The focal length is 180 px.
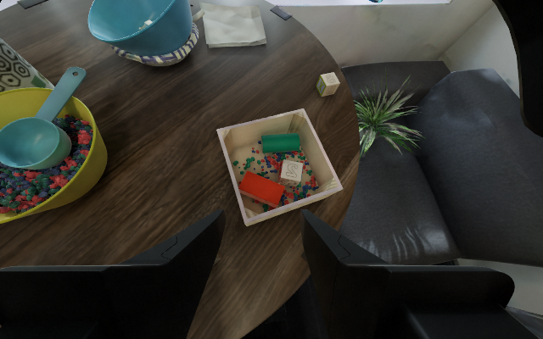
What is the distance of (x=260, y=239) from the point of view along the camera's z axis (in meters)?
0.263

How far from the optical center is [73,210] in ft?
0.830

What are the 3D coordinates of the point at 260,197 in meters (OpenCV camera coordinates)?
(-0.016, 0.039, 0.249)

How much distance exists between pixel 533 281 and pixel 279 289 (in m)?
1.612

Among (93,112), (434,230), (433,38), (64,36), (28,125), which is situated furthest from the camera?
(433,38)

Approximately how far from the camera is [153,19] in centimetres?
35.7

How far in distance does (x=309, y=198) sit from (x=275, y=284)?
127mm

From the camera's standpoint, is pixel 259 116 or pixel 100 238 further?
pixel 259 116

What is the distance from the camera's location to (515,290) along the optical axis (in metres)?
1.034

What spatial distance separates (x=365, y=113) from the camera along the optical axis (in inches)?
36.41

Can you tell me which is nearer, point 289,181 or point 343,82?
point 289,181

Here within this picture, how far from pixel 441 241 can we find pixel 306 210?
4.127 feet

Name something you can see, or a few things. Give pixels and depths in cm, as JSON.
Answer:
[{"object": "potted plant", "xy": [371, 129], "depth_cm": 94.7}, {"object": "wooden cube", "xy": [331, 80], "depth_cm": 34.1}, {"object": "teal measuring scoop", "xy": [20, 140], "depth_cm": 22.8}, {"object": "yellow bowl", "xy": [82, 176], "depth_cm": 21.6}, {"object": "wooden box", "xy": [244, 132], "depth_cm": 27.1}, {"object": "block", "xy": [295, 170], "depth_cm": 26.6}]

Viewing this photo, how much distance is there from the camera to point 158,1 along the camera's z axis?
1.127 feet

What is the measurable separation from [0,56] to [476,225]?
1567 millimetres

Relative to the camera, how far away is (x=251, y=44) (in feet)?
1.284

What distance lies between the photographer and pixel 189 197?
274mm

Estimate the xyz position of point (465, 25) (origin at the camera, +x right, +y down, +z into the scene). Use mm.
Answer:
(1126, -835, 1054)
